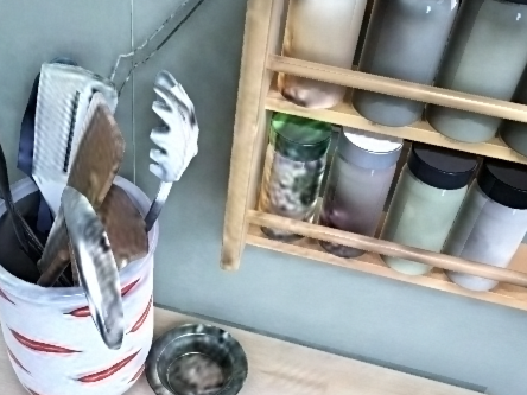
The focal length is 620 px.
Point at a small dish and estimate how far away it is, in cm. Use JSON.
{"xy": [185, 373], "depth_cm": 60.1}
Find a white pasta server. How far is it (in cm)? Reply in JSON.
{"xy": [176, 160], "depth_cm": 41.8}
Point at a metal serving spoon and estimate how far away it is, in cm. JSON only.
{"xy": [83, 243], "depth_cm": 34.1}
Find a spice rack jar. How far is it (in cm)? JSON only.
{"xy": [496, 2], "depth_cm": 32.9}
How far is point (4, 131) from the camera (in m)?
0.568
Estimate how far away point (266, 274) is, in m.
0.601
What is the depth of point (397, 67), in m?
0.359
